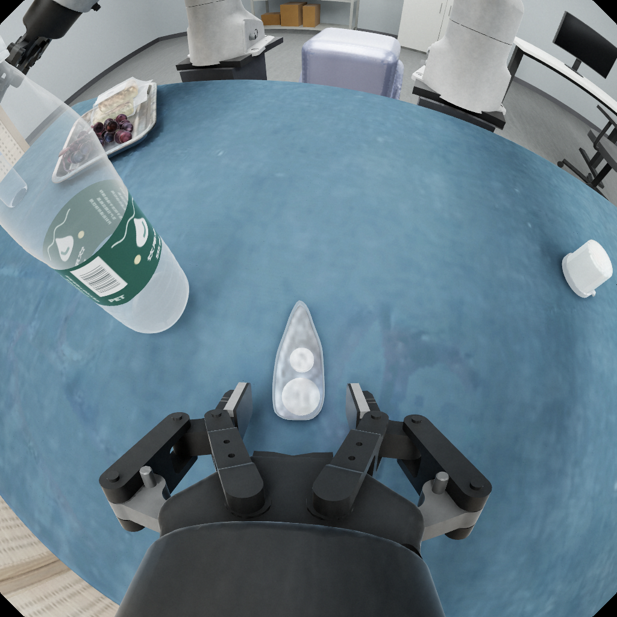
right of the claw: the white tapered cylinder seen at (595,269)? Answer yes or no.
Answer:
yes
right of the claw: point (327,411)? Answer yes or no.
Answer:
yes
right of the claw: point (134,165)? Answer yes or no.
Answer:
no
right of the claw: point (447,357)? Answer yes or no.
Answer:
yes
From the tips of the fingers, how far is it to the clear correction tape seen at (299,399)? Tell me briefly.
Answer:
Close to 13 millimetres.
The white tapered cylinder seen at (595,269) — how far ahead of the fingertips along the approach axis? Tell me briefly.
Answer:
Around 41 millimetres to go.
